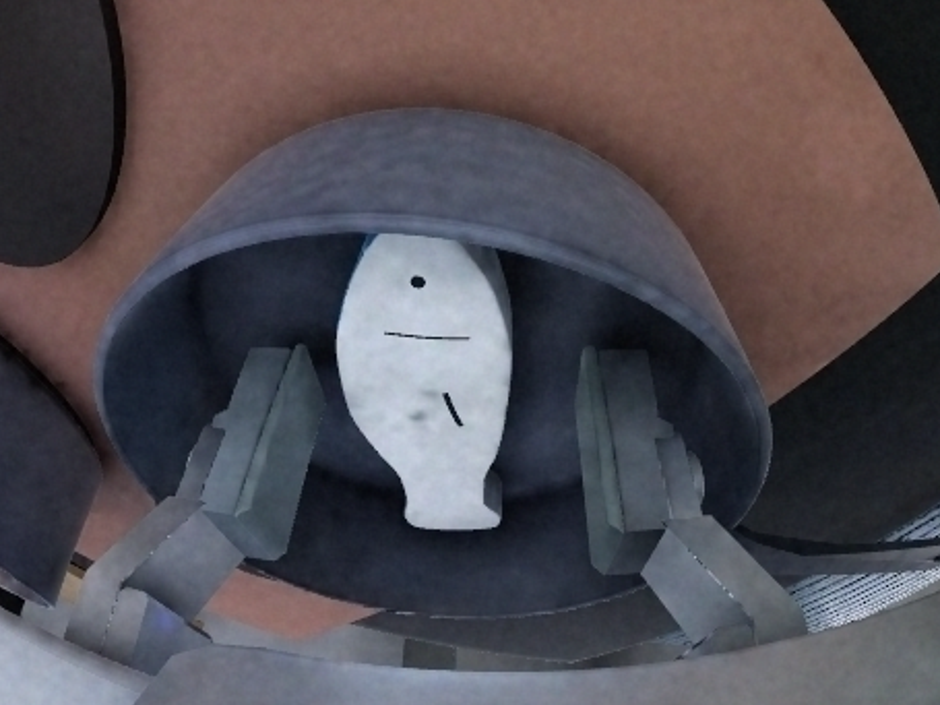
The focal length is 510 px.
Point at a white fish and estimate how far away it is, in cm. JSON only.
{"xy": [395, 352], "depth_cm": 8.6}
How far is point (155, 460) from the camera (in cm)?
8.5
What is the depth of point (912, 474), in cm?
25.4
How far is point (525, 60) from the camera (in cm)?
7.3
